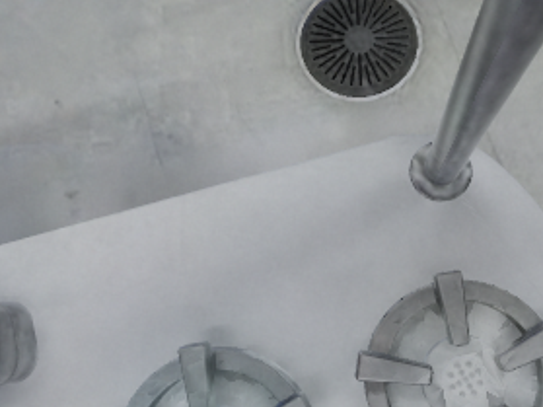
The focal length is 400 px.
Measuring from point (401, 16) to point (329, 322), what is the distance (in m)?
0.72

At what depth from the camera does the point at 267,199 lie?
30.3 centimetres

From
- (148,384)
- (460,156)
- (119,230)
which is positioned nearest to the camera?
(460,156)

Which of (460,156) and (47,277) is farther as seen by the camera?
(47,277)

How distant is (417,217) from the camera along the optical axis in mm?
273

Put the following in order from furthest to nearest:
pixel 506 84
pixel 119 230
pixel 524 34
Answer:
1. pixel 119 230
2. pixel 506 84
3. pixel 524 34

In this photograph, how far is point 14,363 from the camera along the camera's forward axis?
301mm

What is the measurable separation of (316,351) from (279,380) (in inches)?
1.22

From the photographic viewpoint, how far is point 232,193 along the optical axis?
31.1cm

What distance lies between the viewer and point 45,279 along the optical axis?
32.8 centimetres

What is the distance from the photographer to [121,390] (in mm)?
295

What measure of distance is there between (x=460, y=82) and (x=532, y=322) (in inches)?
6.67

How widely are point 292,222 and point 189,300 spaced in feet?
0.30

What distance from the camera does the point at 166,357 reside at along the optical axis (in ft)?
0.96

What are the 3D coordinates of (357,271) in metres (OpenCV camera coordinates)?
(0.063, 0.049, 0.274)

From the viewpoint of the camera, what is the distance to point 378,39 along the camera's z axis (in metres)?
0.80

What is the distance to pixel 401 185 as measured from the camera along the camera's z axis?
0.28m

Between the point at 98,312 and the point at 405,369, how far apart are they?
8.59 inches

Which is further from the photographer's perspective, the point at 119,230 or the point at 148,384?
the point at 119,230

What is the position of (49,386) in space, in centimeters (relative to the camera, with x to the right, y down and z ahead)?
(-14.6, 13.0, 30.8)

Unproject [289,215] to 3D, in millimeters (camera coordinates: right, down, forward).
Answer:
(17, 11, 296)

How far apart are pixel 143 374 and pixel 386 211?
0.670 feet

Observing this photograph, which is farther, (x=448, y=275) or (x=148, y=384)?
(x=148, y=384)
